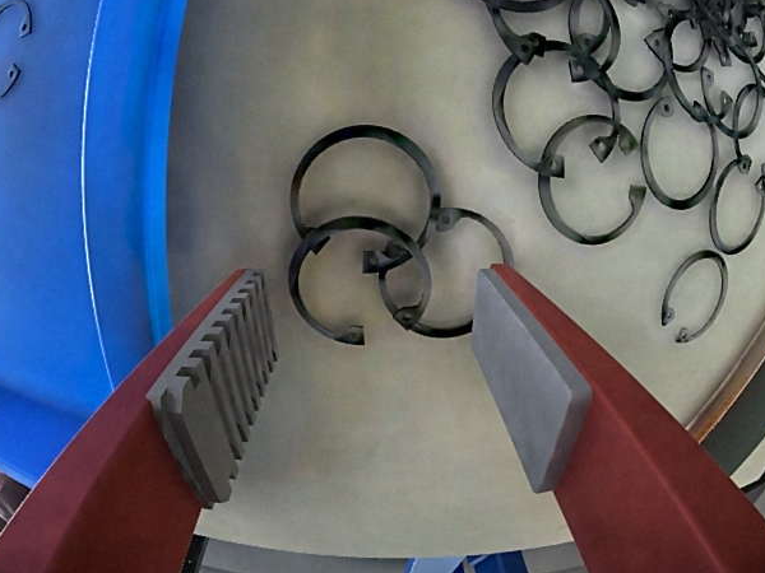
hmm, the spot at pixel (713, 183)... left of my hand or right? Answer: right
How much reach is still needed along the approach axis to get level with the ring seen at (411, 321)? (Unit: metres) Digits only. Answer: 0.017
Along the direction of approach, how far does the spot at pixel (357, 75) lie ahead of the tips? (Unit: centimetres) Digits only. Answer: 2.1
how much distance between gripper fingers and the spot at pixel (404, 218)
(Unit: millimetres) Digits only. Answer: 27
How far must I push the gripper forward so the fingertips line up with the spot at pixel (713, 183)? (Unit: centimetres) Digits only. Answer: 2.0
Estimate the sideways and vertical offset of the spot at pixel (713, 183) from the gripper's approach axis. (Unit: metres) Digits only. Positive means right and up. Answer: 0.109, 0.031
